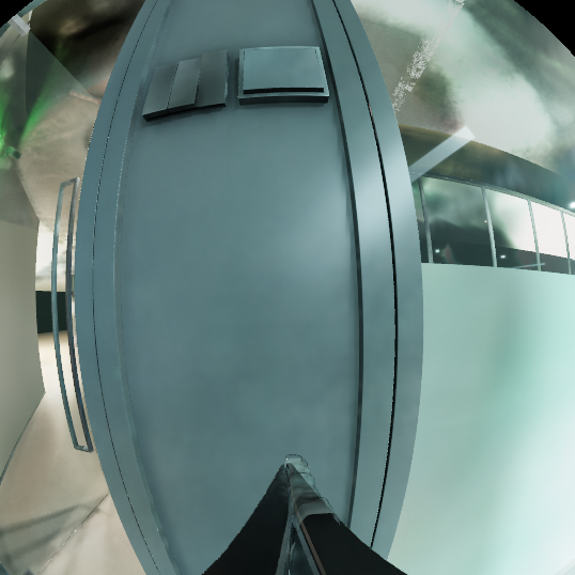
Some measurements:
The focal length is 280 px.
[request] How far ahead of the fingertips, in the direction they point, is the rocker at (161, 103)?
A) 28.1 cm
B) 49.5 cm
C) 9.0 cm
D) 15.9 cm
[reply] D)
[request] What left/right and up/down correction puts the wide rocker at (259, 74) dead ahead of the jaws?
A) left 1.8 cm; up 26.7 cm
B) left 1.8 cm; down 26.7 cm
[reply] A)
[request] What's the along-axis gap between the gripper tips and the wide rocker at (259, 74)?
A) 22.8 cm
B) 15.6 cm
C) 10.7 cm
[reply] B)
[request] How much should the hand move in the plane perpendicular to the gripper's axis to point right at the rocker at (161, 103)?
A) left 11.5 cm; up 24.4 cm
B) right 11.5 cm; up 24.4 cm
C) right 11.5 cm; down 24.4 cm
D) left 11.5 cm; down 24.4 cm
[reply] A)
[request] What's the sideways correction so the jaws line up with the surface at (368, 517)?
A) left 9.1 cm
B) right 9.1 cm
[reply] B)
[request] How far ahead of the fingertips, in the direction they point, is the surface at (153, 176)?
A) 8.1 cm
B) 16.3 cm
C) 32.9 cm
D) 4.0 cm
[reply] B)
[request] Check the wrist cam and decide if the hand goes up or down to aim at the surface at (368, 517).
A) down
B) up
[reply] A)
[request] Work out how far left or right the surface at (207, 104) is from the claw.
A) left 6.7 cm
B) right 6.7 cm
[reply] A)
